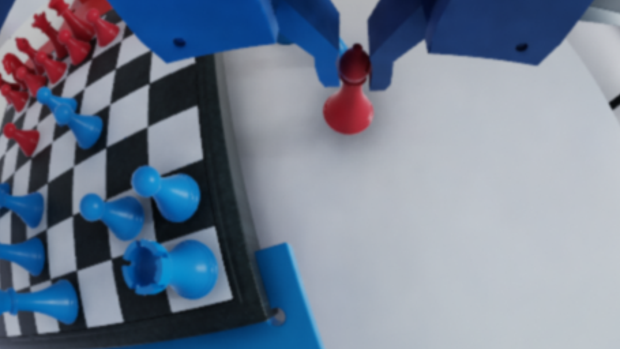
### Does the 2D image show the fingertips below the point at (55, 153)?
No.

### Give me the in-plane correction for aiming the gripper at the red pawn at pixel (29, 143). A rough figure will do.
Approximately 15cm to the left and 1cm down.

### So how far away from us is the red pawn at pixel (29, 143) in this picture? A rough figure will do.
8cm or so.

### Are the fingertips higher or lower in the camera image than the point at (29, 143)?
In the camera image, the fingertips appear higher than the point at (29, 143).

